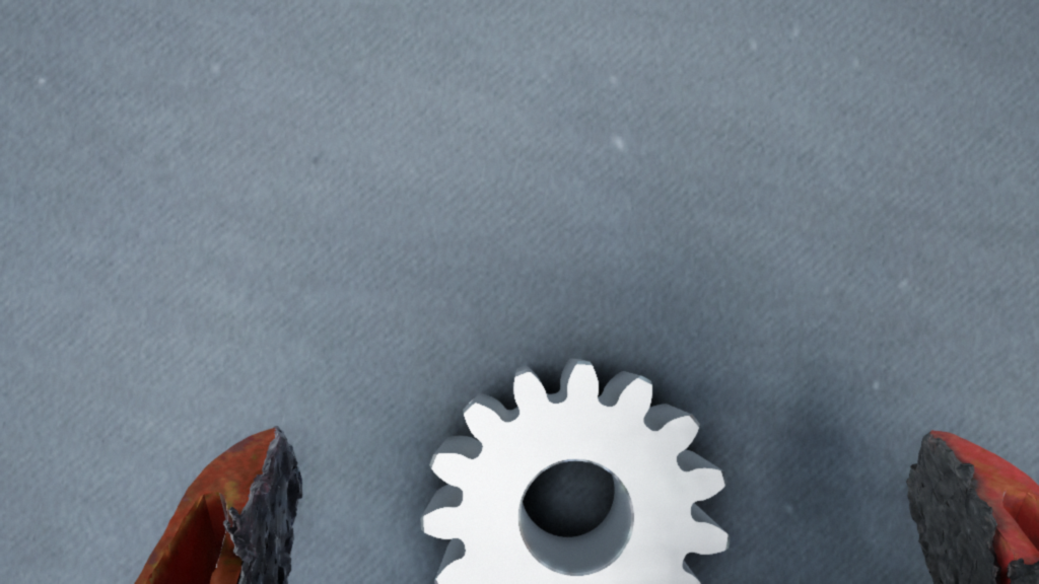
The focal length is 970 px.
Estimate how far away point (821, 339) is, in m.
0.159
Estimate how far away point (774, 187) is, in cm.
16.1
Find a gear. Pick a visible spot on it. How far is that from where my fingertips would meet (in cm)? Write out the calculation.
Where the fingertips would meet: pixel (607, 476), depth ≈ 10.8 cm
Gear: pixel (643, 554), depth ≈ 13.2 cm
Ahead = object depth - fingertip depth = 13.2 - 10.8 = 2.4 cm
Right of the fingertips ≈ 0.7 cm
Down from the fingertips ≈ 1.5 cm
Total distance = √(ahead² + right² + down²) = √(2.4² + 0.7² + 1.5²) = 2.9 cm
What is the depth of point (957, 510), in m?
0.096
